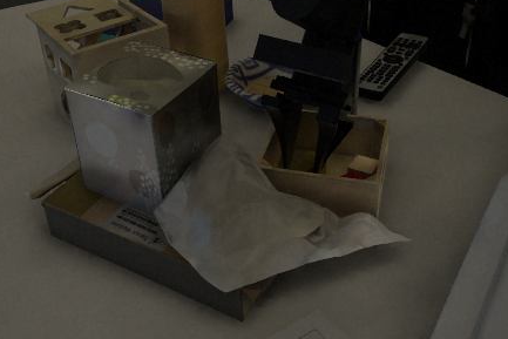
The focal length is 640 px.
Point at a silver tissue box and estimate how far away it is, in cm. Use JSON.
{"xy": [147, 117], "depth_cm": 58.1}
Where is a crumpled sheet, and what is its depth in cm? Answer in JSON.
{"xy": [221, 234], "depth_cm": 61.2}
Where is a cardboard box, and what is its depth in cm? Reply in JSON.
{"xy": [126, 238], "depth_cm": 63.3}
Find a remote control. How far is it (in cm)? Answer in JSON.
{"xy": [374, 82], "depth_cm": 91.8}
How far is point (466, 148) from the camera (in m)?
0.798
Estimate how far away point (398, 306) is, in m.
0.592
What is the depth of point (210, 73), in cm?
64.9
